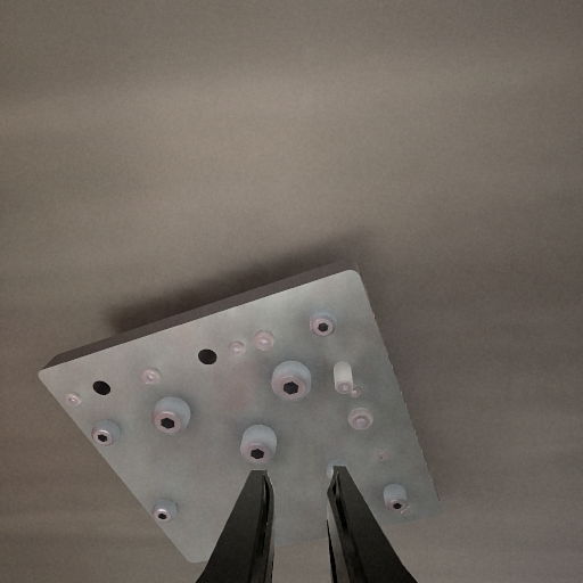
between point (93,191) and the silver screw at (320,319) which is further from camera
The more distant is point (93,191).

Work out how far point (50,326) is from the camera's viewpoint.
Depth: 173 millimeters.

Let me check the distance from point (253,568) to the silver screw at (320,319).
I get 62 millimeters.

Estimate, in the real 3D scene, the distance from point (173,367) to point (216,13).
About 111 millimeters.

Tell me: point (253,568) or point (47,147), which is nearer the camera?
Point (253,568) is the nearer one.

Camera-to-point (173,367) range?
Estimated at 130 millimeters.

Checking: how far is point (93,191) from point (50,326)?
Just about 67 millimeters.

